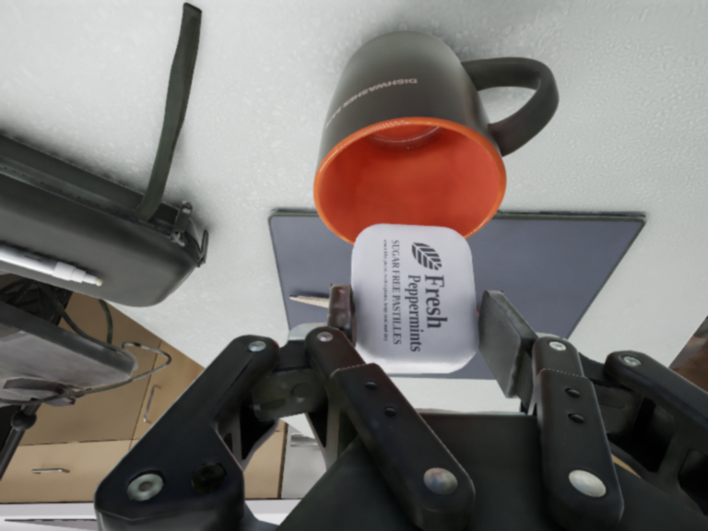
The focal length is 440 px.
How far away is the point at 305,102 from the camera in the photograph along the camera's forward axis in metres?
0.262

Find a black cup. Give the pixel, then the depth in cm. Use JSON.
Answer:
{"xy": [418, 164], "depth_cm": 26.6}

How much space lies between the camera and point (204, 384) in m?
0.100

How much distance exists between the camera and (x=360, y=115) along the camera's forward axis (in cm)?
18.1

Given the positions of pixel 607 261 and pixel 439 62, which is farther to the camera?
pixel 607 261

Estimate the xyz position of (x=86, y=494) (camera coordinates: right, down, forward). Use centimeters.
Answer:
(-71.1, 60.9, 116.7)

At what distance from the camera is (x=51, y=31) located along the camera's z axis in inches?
9.05

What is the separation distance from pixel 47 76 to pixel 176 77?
0.251 ft

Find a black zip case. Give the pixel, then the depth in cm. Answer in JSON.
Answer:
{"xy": [94, 234], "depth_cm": 28.8}

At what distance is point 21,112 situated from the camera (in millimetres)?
272

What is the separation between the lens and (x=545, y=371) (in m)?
0.106

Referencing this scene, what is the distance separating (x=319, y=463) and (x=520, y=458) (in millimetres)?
1063

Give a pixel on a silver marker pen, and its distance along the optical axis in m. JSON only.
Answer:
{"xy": [57, 268], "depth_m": 0.303}

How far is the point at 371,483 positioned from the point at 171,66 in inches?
9.72

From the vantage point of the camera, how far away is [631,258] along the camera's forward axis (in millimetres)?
385

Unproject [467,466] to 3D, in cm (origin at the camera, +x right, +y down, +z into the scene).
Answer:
(2.2, 3.9, 8.4)

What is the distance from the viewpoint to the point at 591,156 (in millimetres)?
292

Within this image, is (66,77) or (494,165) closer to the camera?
(494,165)

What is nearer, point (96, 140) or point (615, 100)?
point (615, 100)

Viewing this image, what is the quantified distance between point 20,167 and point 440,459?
30.9 centimetres
